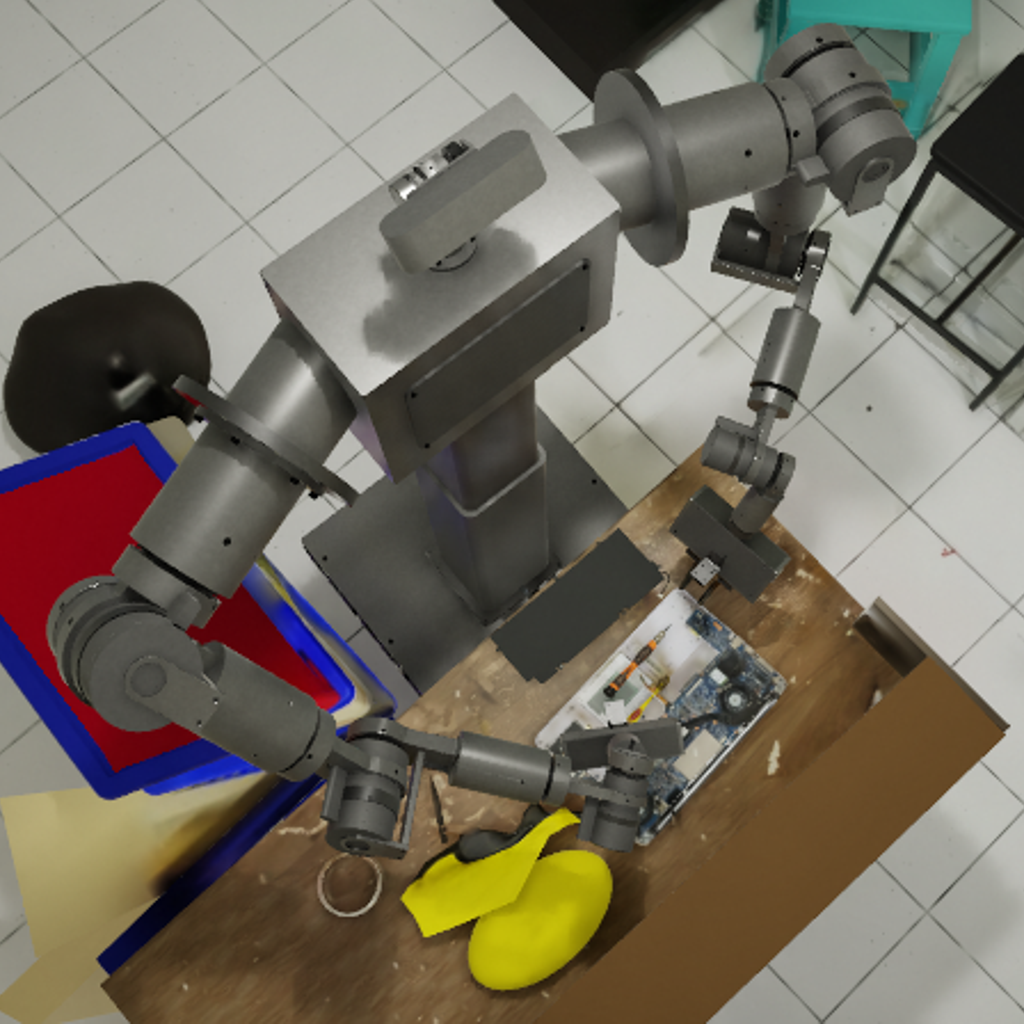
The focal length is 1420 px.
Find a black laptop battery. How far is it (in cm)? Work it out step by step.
Location: (586, 604)
Endpoints: (505, 657), (638, 548)
Apparent span = sqrt((638 - 505)**2 + (657 - 548)**2) = 172 px
Actual span ~ 27.5 cm
Distance = focal length * actual span / apparent span = 1420 * 27.5 / 172 = 227.0 cm
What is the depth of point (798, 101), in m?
1.561
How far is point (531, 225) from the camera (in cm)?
141.0
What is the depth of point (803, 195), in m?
1.813
